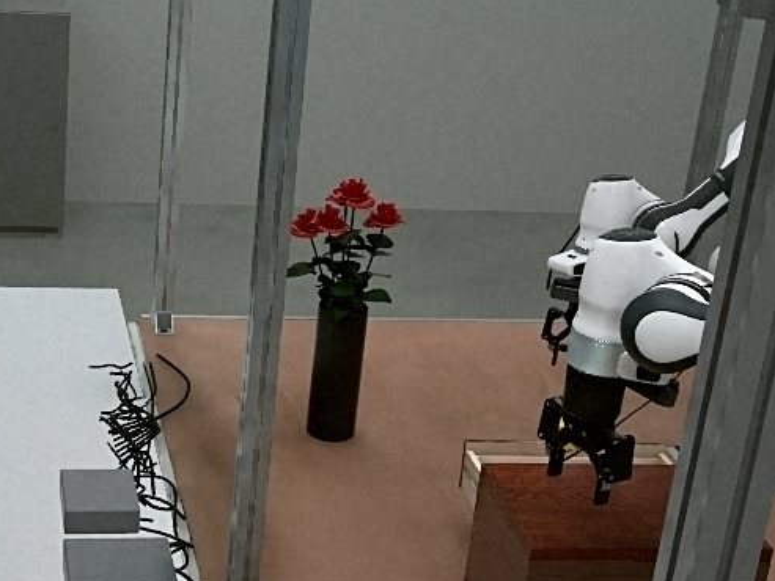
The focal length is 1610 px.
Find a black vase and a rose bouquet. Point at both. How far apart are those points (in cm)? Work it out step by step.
Black vase: pixel (327, 424), depth ≈ 289.4 cm
Rose bouquet: pixel (341, 292), depth ≈ 280.9 cm
Difference in the image plane ≈ 23.3 cm
Depth difference = 289.4 − 280.9 = 8.5 cm
Distance = √(difference in the image plane² + depth difference²) = √(23.3² + 8.5²) = 24.8 cm
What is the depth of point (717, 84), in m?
3.343
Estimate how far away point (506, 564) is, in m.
2.271
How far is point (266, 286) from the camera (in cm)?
206.7
